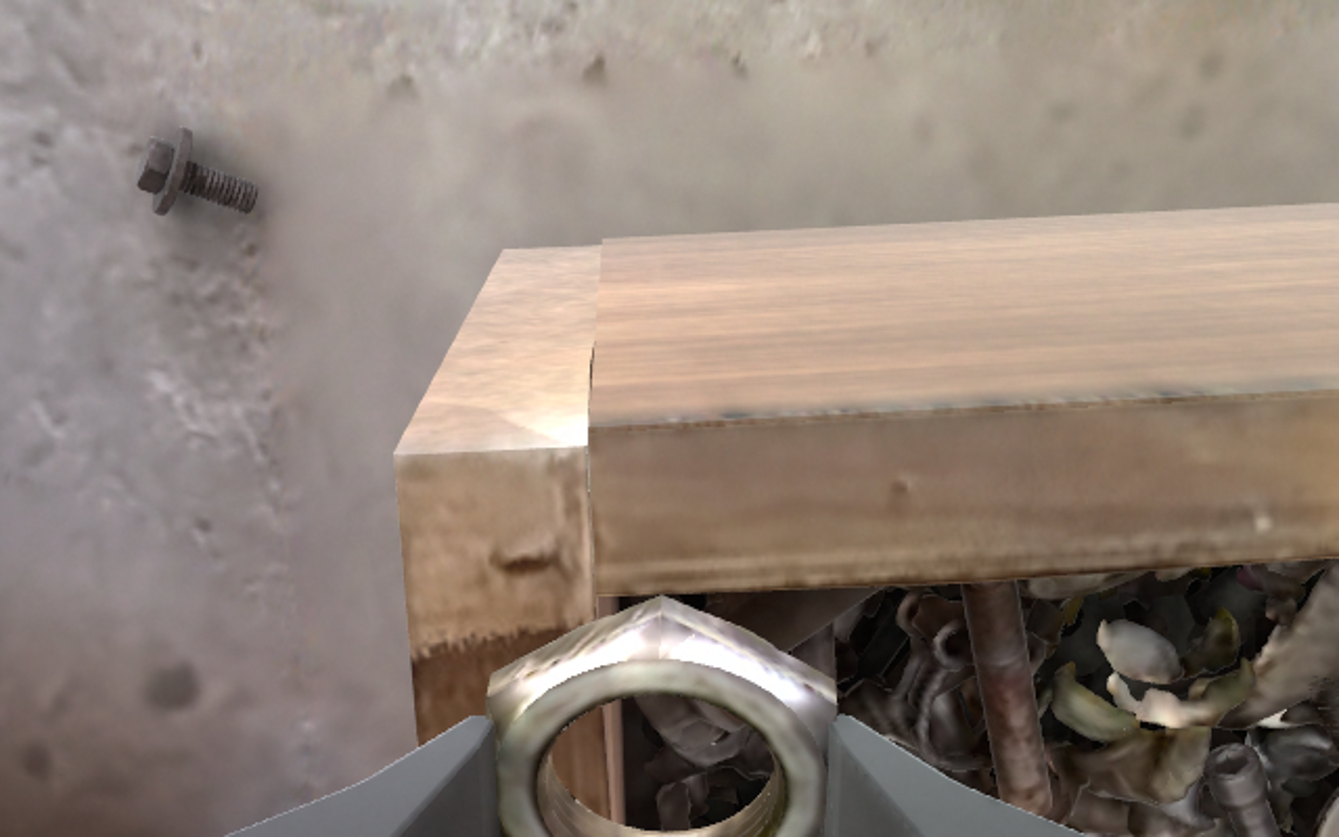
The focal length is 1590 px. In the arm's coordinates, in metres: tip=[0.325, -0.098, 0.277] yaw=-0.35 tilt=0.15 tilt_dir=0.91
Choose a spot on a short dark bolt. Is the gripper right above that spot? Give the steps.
Short dark bolt: at (160, 168)
Spot straight below the gripper: (627, 392)
Offset right in the picture ≈ -0.106 m
Offset up in the picture ≈ 0.049 m
Picture right, in the arm's axes = (cos(yaw), sin(yaw)) = (cos(-0.35), sin(-0.35)) = (0.939, -0.343)
Picture up, in the arm's axes = (-sin(yaw), cos(yaw)) = (0.343, 0.939)
Move = offset right * picture right + offset up * picture up = -0.106 * (0.939, -0.343) + 0.049 * (0.343, 0.939) = (-0.083, 0.082) m
Target = tip + move = (0.325, -0.098) + (-0.083, 0.082) = (0.242, -0.016) m
Distance to move = sqrt((-0.083)^2 + 0.082^2) = 0.117 m
Lined up (within 0.02 m)? 0.117 >= 0.02, so no
